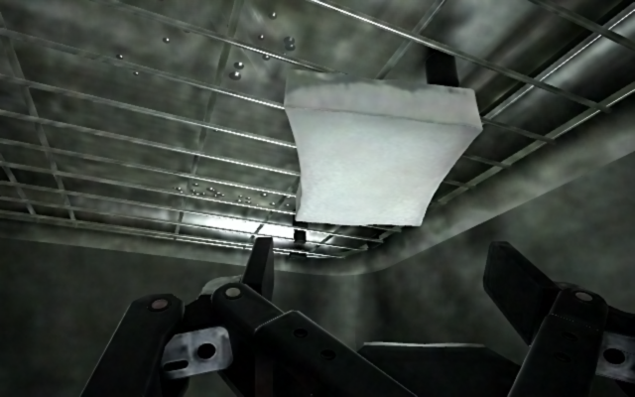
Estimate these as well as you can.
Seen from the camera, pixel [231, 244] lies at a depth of 34.8 centimeters.
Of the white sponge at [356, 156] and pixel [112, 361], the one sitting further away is the white sponge at [356, 156].
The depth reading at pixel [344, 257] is 36.9 centimeters.
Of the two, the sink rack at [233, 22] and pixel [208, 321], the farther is the sink rack at [233, 22].
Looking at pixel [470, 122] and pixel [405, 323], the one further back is pixel [405, 323].
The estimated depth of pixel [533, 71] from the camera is 19.0 centimeters.
